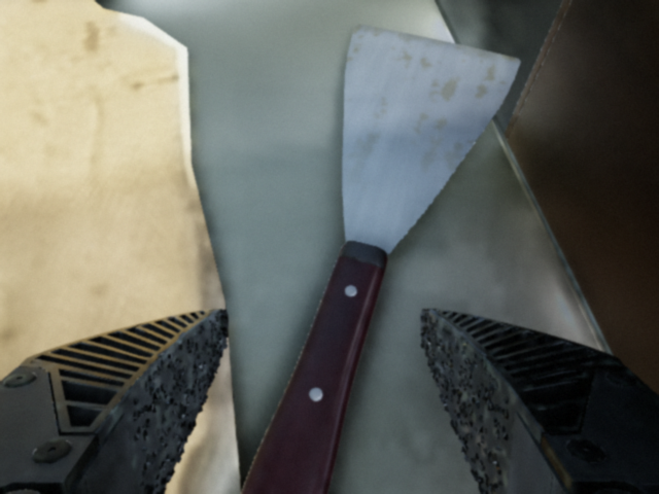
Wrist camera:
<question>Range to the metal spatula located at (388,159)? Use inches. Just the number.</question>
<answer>8.5</answer>
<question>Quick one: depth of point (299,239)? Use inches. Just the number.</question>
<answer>8.0</answer>
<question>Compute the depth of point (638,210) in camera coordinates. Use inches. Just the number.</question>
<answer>6.1</answer>
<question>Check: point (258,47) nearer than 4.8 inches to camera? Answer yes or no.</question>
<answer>No.</answer>
